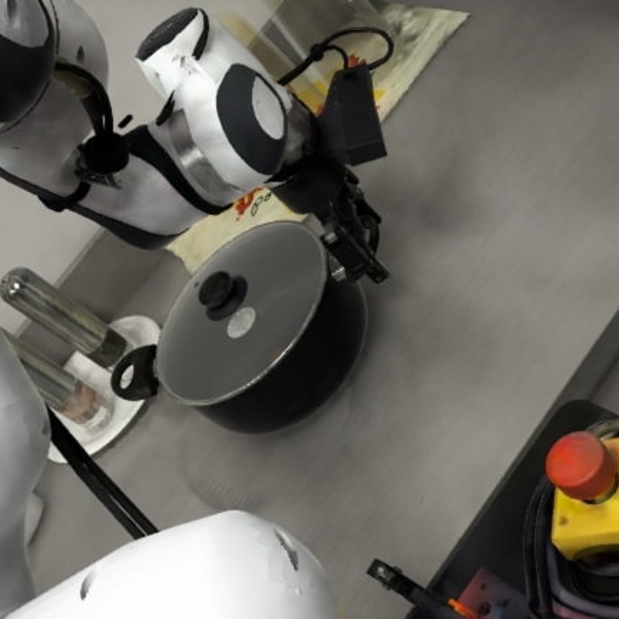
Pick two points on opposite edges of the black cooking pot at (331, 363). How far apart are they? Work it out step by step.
Real span ≈ 21.7 cm
Edges: (233, 432), (360, 286)
Span in pixels = √((360 - 233)² + (432 - 286)²) = 194 px
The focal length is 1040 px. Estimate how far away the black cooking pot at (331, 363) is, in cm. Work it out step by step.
Depth = focal length · real span / span in pixels = 1040 · 21.7 / 194 = 116.3 cm
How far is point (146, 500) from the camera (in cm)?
125.7
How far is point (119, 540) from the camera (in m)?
1.244
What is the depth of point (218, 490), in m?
1.192
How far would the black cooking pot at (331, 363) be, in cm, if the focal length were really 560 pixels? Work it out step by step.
Depth = focal length · real span / span in pixels = 560 · 21.7 / 194 = 62.6 cm
